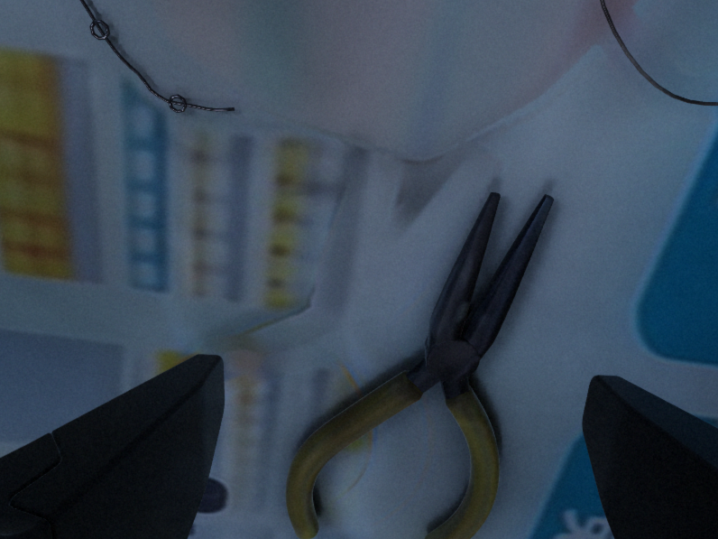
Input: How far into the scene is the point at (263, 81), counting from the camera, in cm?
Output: 14.6 centimetres.
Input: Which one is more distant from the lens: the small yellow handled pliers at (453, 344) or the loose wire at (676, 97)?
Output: The small yellow handled pliers.
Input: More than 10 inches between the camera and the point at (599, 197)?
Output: No.
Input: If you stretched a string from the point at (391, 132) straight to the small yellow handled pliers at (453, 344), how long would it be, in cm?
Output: 5.6 centimetres.
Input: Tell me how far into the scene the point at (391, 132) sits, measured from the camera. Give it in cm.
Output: 15.1 centimetres.
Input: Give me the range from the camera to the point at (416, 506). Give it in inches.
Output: 8.6 inches.
